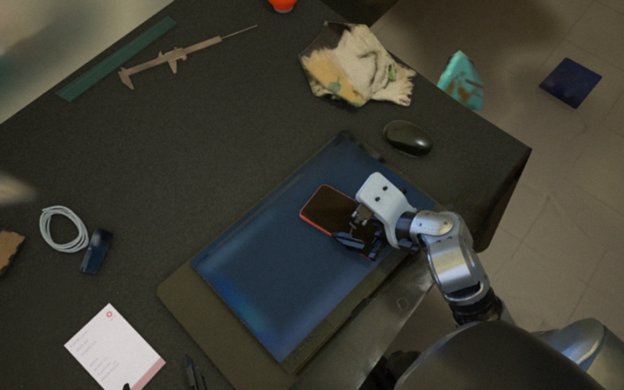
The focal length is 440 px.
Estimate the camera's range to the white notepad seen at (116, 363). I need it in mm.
675

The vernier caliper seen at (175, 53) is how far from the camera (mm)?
945

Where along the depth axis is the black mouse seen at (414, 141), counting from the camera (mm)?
827

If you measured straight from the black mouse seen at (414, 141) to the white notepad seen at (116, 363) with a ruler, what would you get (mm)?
631

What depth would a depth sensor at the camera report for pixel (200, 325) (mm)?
685

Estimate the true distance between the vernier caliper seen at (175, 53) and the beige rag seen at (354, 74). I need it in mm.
389

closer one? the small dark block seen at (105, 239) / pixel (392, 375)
small dark block seen at (105, 239)

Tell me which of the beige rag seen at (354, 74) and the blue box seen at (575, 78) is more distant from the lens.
blue box

